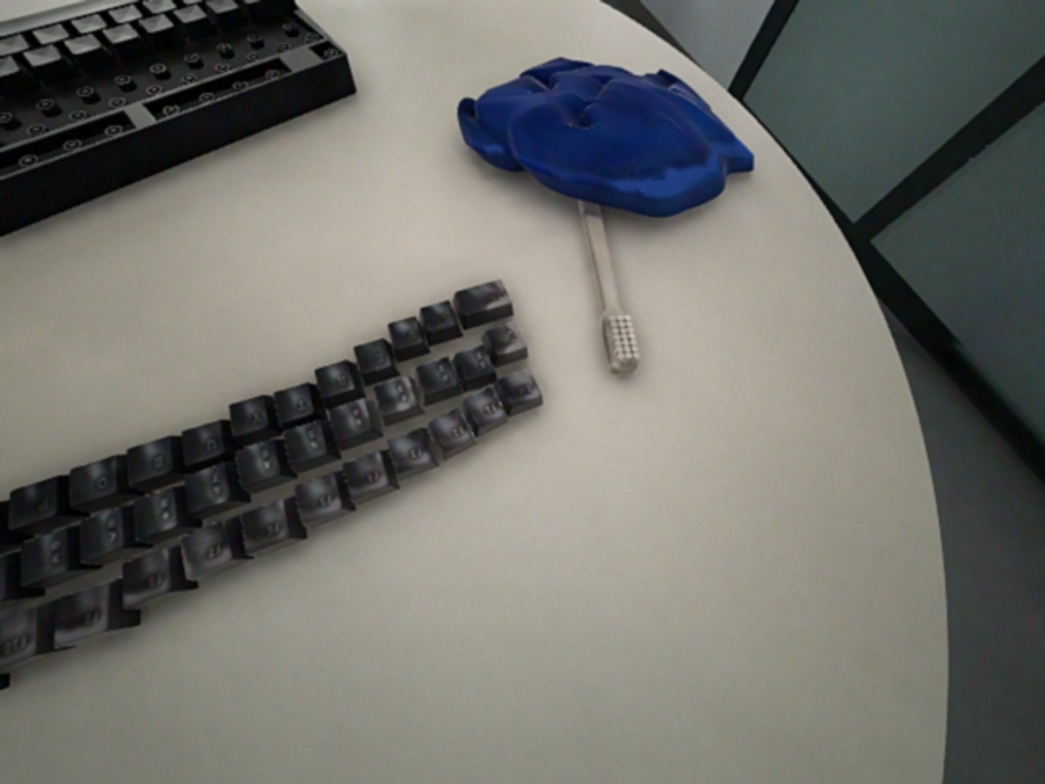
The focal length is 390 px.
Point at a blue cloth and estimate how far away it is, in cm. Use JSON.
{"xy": [565, 138], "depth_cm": 20.0}
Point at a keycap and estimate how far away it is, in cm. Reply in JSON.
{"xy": [508, 343], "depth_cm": 18.4}
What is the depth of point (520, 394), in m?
0.175
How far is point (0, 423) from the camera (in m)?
0.161
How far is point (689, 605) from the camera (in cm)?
15.8
